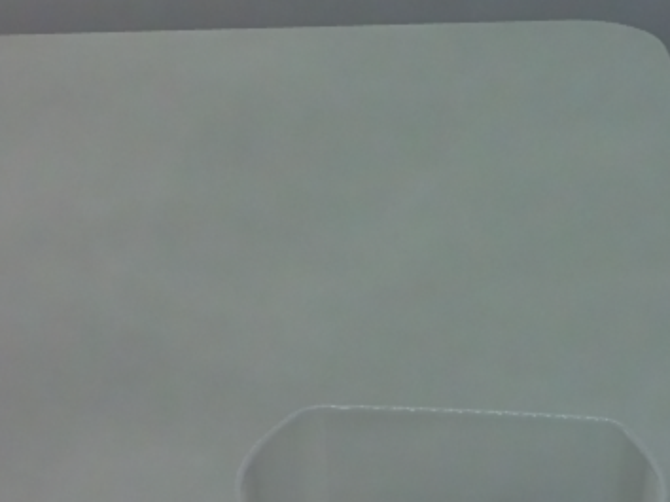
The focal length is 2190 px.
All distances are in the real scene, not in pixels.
Prompt: How much distance lies between the spot at (222, 436) and the spot at (103, 82), point to point?
Response: 25 cm.

Prompt: How far is the spot at (103, 82) from me, looking through this camera?
Response: 75 cm.

Prompt: Which has the lower depth value, the spot at (470, 101) or the spot at (203, 296)?
Response: The spot at (203, 296).

